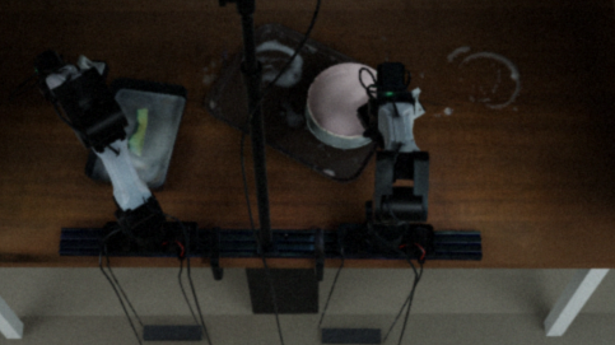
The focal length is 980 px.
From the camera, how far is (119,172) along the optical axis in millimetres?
1853

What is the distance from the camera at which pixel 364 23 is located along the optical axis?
93.20 inches

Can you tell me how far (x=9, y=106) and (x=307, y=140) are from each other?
704mm

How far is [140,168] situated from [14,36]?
19.79 inches

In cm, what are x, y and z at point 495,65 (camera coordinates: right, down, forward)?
(43.7, -24.8, 230.9)

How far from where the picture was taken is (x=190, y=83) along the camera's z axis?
2.293 m

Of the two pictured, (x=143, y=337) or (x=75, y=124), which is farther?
(x=143, y=337)

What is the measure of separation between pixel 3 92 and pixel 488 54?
114.3 centimetres

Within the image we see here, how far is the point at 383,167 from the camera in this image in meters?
1.680

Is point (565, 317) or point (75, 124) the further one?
point (565, 317)

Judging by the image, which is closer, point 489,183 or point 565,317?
point 489,183

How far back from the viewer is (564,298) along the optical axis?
2.566 metres

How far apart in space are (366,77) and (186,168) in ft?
1.481

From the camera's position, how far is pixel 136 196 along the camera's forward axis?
1922 mm

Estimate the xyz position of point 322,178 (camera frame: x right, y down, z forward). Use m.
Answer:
(0.033, 0.014, 2.175)

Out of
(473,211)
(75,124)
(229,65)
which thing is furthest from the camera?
(229,65)

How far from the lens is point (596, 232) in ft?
6.928

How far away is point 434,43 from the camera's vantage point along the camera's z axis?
233.8 centimetres

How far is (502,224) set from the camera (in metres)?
2.121

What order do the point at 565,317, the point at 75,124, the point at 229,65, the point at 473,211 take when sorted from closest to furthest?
1. the point at 75,124
2. the point at 473,211
3. the point at 229,65
4. the point at 565,317

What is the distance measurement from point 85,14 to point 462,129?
3.119 feet

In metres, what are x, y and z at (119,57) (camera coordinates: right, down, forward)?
(-0.450, -0.274, 2.328)

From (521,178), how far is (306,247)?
501 mm
